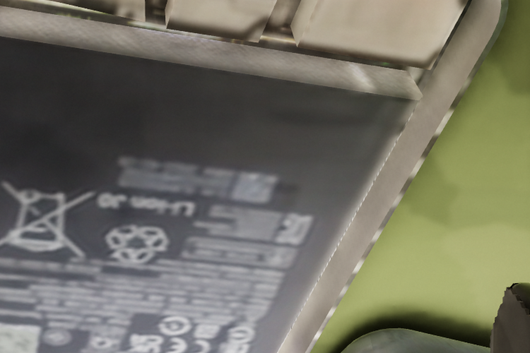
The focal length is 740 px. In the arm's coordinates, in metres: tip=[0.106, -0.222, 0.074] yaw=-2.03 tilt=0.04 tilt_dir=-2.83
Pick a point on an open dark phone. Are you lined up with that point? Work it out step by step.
Open dark phone: pixel (133, 197)
Spot straight below the gripper: (180, 218)
Offset right in the image: about -0.007 m
Offset up in the image: about 0.005 m
Image right, in the arm's axes = (cos(yaw), sin(yaw)) = (cos(-2.03), sin(-2.03)) = (-0.443, -0.896)
Image up, in the arm's axes = (-sin(yaw), cos(yaw)) = (0.896, -0.443)
Move = offset right * image right + offset up * image up = -0.007 * (-0.443, -0.896) + 0.005 * (0.896, -0.443) = (0.008, 0.004) m
New position = tip + move = (0.106, -0.222) + (0.008, 0.004) = (0.114, -0.218) m
Distance to move = sqrt(0.008^2 + 0.004^2) = 0.009 m
Lined up (within 0.02 m)? 0.009 < 0.02, so yes
